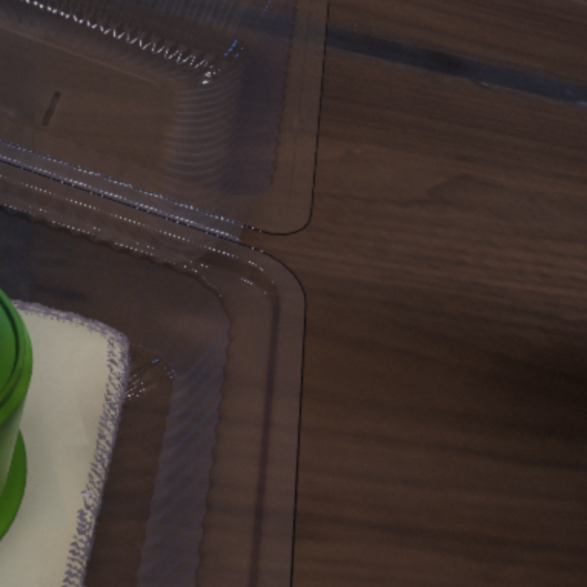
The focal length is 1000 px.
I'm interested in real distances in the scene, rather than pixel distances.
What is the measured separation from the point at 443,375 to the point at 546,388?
0.111ft

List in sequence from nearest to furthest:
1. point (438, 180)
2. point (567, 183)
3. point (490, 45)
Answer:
1. point (438, 180)
2. point (567, 183)
3. point (490, 45)

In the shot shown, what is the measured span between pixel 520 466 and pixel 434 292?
61 mm

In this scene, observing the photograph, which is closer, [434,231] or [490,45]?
[434,231]

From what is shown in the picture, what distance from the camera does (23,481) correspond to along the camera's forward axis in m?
0.172

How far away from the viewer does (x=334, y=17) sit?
0.411 m

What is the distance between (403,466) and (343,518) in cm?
2.6

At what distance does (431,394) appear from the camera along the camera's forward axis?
27.1 centimetres

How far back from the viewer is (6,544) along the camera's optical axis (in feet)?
0.545

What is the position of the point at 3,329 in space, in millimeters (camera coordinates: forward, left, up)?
(153, 45, -6)

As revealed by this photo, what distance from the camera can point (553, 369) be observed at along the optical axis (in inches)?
11.82

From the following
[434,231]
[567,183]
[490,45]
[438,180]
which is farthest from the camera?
[490,45]

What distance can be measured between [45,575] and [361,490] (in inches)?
3.61

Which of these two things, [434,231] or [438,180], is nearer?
[434,231]

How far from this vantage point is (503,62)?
1.450ft

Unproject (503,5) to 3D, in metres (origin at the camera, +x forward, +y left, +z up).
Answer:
(0.489, -0.098, 0.136)

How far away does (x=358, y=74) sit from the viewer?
0.384 meters

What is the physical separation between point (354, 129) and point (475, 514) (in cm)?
15.5

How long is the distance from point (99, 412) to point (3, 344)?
4.6cm

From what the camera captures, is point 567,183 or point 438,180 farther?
point 567,183

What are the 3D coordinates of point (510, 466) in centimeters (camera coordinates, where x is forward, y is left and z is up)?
(26.4, -5.5, -4.4)

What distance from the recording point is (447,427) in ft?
0.868

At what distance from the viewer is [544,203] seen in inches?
14.48
